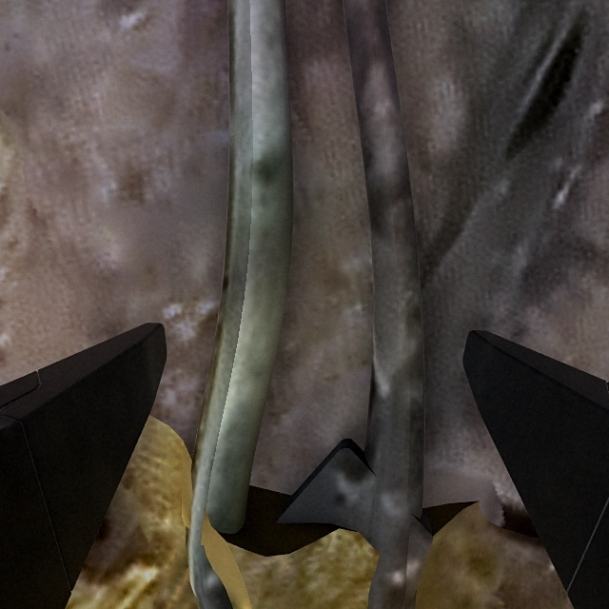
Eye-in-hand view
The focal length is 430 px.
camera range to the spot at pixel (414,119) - 11.9 centimeters
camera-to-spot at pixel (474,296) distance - 12.5 centimeters
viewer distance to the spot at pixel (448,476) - 13.2 centimeters
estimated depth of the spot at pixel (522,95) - 11.8 centimeters
